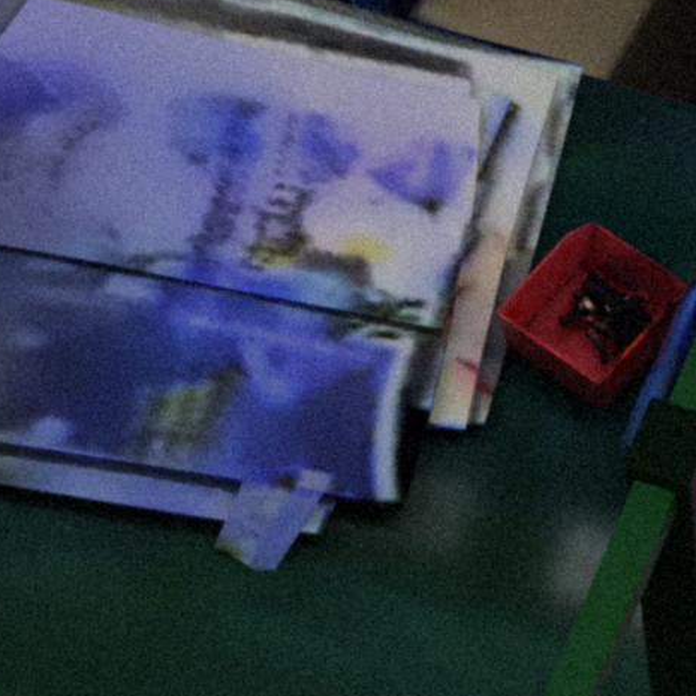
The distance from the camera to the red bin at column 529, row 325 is 3.29 m.
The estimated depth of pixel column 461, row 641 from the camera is 3.15 m.
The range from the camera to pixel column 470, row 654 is 3.15 m.
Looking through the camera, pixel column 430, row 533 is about 3.20 m away.
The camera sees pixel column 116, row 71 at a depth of 3.43 m.
